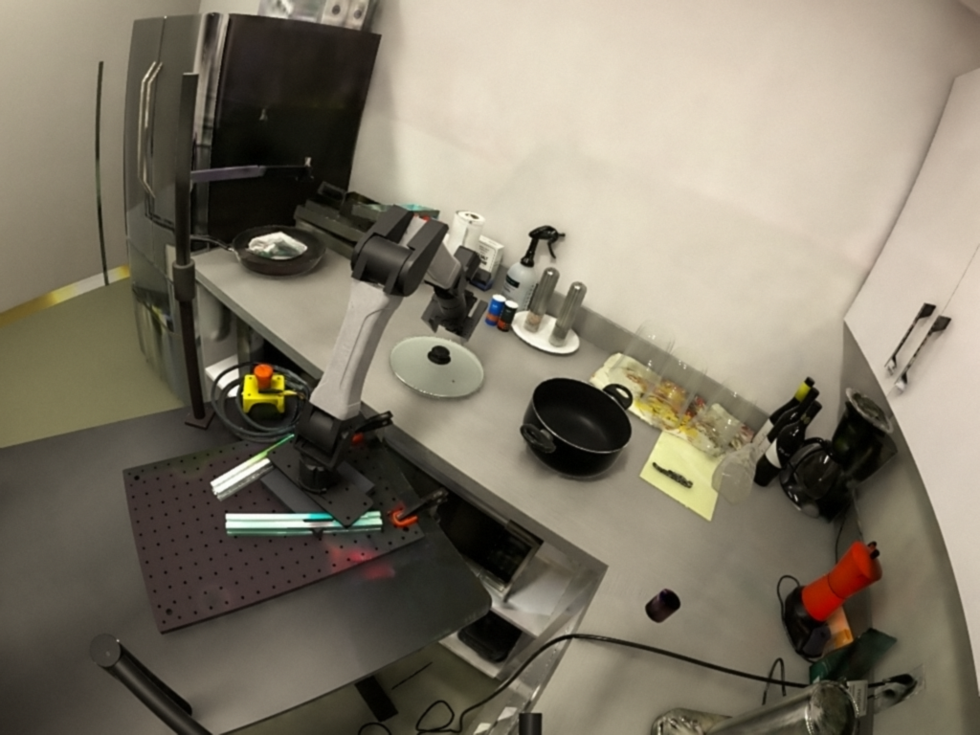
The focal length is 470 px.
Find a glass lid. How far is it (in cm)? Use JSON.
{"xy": [434, 379], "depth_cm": 109.7}
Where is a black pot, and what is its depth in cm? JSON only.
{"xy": [558, 414], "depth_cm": 115.3}
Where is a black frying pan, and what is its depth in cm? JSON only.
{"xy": [307, 264], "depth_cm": 132.1}
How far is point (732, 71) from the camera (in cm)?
98.2
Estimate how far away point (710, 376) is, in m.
1.37
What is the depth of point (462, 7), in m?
1.26
